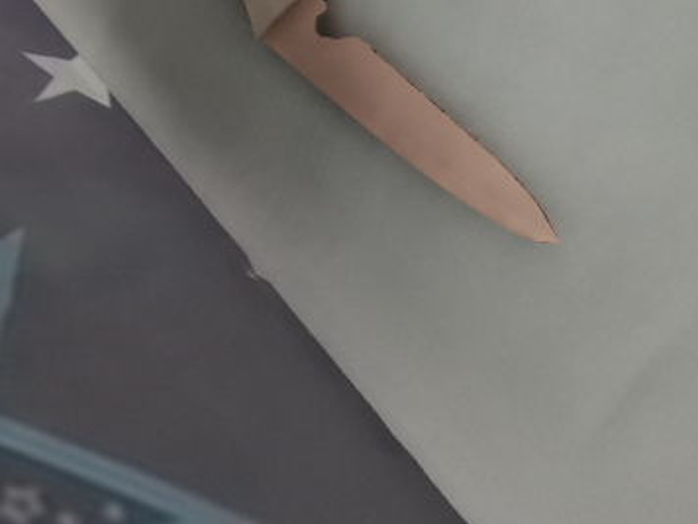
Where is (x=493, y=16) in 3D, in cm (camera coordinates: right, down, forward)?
(3.7, -6.3, 17.2)

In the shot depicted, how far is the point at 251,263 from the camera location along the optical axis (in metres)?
0.250

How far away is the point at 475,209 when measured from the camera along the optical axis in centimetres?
18.6

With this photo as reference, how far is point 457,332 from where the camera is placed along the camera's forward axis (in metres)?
0.202

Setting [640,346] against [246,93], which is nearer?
[640,346]

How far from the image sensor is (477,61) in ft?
0.584

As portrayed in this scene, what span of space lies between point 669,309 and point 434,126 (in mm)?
73

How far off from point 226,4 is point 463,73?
0.096 meters

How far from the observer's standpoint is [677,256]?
16.0cm

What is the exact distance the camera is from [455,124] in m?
0.182

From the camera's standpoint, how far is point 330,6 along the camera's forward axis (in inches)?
7.97

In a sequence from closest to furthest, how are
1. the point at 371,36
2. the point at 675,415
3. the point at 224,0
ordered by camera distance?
the point at 675,415
the point at 371,36
the point at 224,0

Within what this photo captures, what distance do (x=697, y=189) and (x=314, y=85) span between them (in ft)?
0.369

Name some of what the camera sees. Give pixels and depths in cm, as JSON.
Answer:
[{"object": "pink bladed paring knife", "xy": [485, 187], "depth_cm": 18.2}]

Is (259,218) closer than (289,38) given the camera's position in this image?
No

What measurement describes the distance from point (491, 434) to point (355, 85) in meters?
0.107

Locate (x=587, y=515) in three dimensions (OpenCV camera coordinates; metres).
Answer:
(0.062, 0.065, 0.191)

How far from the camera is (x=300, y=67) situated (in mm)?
208
